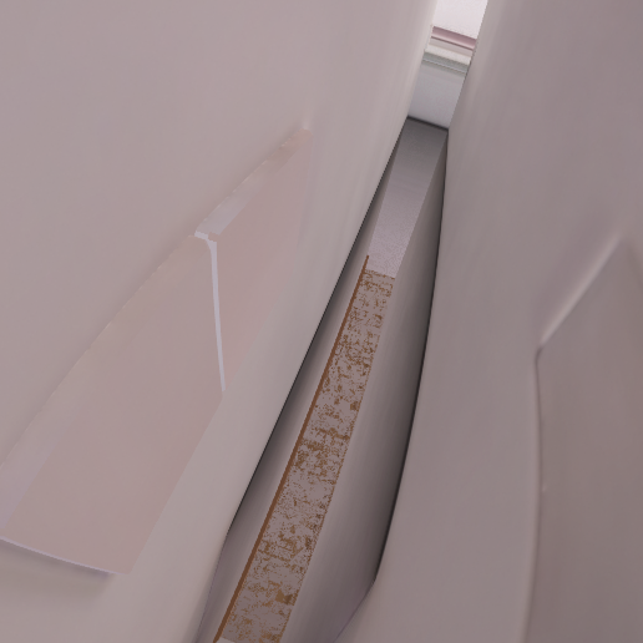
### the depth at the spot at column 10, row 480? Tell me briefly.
4.9 centimetres.

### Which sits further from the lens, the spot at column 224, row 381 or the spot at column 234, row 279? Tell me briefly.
Looks like the spot at column 224, row 381.

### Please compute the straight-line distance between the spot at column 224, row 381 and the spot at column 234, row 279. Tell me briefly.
Around 5.0 centimetres, point to point.

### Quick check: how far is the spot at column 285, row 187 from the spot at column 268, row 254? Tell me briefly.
Estimated: 2.8 centimetres.

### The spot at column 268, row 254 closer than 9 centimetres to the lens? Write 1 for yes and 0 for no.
0

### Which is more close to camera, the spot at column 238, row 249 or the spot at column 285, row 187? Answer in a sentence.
I'd say the spot at column 238, row 249.

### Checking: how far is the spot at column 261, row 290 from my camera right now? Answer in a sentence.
The depth is 16.4 centimetres.

